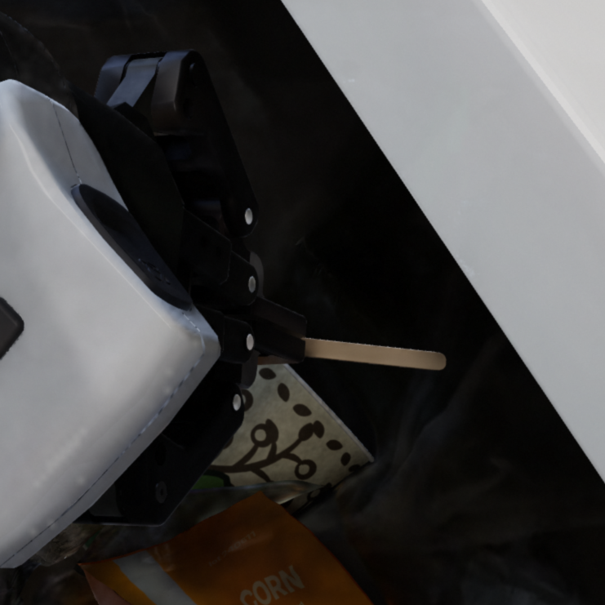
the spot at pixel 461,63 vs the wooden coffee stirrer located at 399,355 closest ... The spot at pixel 461,63
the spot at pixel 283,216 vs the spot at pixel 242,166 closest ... The spot at pixel 242,166
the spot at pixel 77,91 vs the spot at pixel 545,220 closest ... The spot at pixel 545,220
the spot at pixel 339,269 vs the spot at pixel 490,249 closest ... The spot at pixel 490,249
